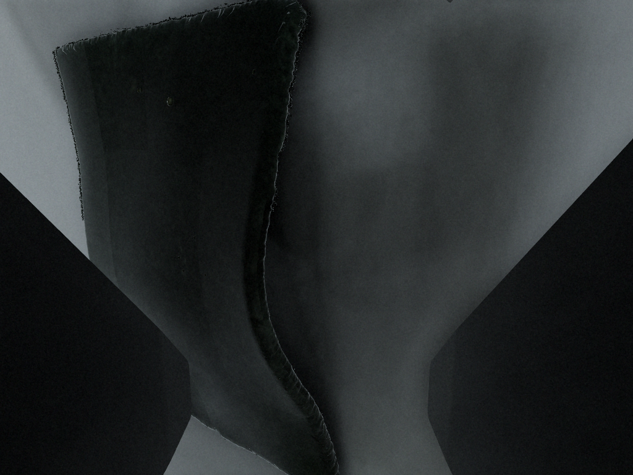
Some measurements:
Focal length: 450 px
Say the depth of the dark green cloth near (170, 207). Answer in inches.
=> 5.2in.
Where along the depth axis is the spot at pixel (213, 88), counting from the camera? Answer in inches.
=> 4.5in.
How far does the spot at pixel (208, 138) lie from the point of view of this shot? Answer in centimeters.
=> 11.8cm.
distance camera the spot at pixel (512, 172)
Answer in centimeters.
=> 8.6cm.
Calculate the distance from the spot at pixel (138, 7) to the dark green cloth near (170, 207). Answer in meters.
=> 0.066m.
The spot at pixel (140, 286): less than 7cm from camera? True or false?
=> False.
